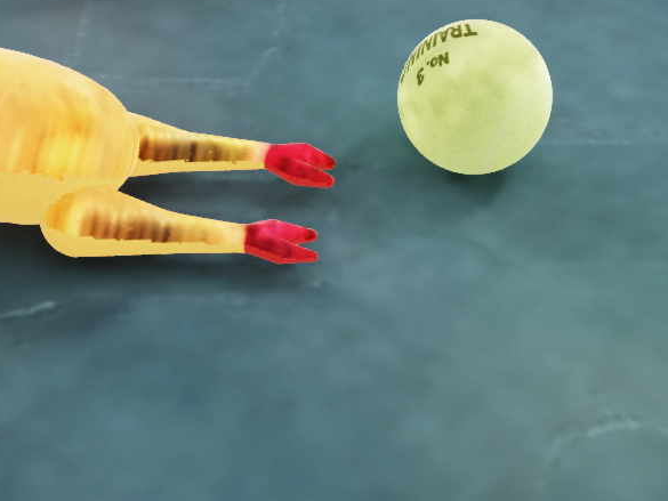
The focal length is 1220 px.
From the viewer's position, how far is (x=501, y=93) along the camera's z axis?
0.496 m

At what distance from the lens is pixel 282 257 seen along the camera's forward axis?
0.476 m

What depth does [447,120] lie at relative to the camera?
501 millimetres

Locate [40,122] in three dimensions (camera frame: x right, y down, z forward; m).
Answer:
(-0.110, -0.048, 0.458)

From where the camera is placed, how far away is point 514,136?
0.504 metres

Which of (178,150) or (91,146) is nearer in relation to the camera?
(91,146)

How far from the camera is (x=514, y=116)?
500mm

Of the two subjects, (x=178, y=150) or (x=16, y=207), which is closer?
(x=16, y=207)

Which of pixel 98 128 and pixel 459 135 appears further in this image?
pixel 459 135

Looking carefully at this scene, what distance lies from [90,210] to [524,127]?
0.590 feet

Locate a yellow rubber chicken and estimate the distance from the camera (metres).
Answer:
[31, 127], 0.457 metres

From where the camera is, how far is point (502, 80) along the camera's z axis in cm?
49.6

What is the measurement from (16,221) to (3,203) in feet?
0.050

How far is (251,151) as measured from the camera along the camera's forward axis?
51.7cm

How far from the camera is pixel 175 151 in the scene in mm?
512

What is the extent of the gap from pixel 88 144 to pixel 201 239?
56 mm

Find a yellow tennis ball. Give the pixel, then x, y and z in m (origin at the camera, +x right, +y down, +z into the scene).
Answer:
(467, 94), at (0.054, -0.064, 0.495)

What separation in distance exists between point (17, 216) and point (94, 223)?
1.24 inches

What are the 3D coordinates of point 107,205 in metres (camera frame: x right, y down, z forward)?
(-0.088, -0.017, 0.473)
